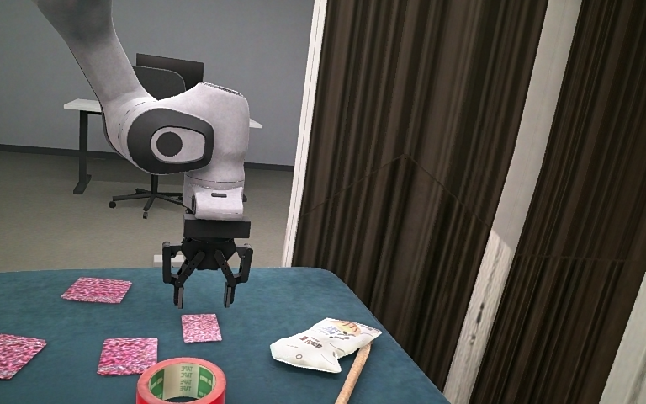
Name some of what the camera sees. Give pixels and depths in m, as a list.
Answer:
- white crumpled snack bag [346, 339]: 0.728 m
- wooden drumstick [340, 400]: 0.610 m
- pink cards [103, 288]: 0.849 m
- pink card [208, 329]: 0.760 m

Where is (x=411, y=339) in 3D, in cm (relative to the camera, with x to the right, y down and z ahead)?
(21.2, 32.9, 112.6)

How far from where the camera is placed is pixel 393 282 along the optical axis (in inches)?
43.82

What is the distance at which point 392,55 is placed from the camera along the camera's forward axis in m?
1.015

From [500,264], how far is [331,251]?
391 mm

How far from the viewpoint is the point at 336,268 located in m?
1.126

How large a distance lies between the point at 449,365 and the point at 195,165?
80.5cm

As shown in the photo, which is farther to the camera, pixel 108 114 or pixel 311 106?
pixel 311 106

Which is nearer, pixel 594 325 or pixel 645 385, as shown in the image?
pixel 645 385

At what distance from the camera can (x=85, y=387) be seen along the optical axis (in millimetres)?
593

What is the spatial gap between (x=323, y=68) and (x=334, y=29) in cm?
8.4

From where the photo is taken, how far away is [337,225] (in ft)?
3.626

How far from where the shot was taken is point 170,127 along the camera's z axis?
598 mm

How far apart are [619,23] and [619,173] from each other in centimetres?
27.8

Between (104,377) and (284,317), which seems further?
(284,317)

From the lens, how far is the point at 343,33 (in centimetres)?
101.3

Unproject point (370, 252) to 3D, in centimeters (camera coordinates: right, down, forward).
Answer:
(11.2, 11.8, 110.7)

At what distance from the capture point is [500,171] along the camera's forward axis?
1.048 meters
